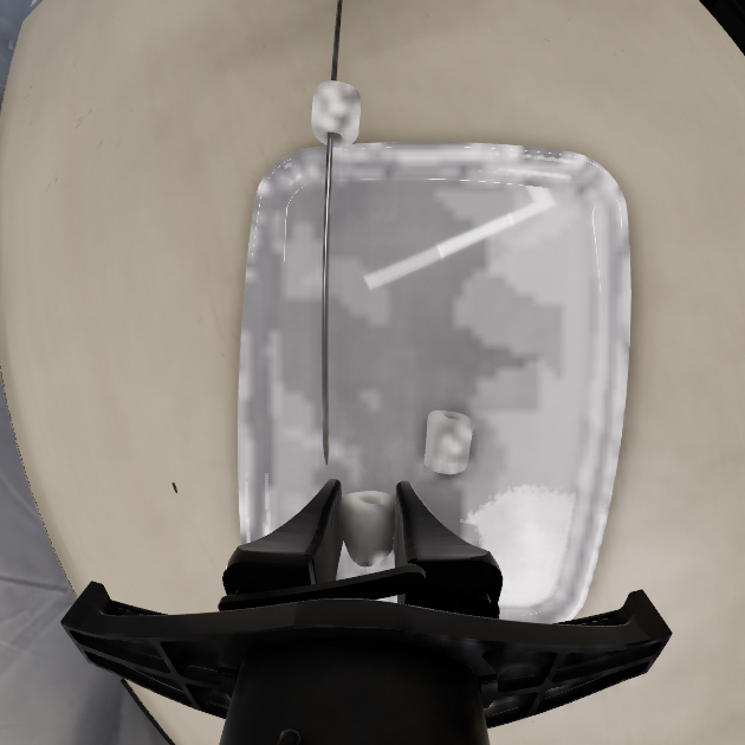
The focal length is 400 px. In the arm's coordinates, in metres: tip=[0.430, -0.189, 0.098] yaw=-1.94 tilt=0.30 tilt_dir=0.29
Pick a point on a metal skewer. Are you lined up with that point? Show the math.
Metal skewer: at (331, 140)
Going straight down, the gripper lands at: (384, 479)
Offset right in the image ≈ -0.013 m
Offset up in the image ≈ 0.148 m
Image right, in the arm's axes = (cos(yaw), sin(yaw)) = (cos(-1.94), sin(-1.94)) = (-0.361, -0.933)
Image up, in the arm's axes = (-sin(yaw), cos(yaw)) = (0.933, -0.361)
Move = offset right × image right + offset up × image up = -0.013 × (-0.361, -0.933) + 0.148 × (0.933, -0.361) = (0.143, -0.041) m
Target = tip + move = (0.430, -0.189) + (0.143, -0.041) = (0.573, -0.230) m
Distance to move = √(0.143² + (-0.041)²) = 0.149 m
Lined up (within 0.02 m)? 0.149 ≥ 0.02, so no
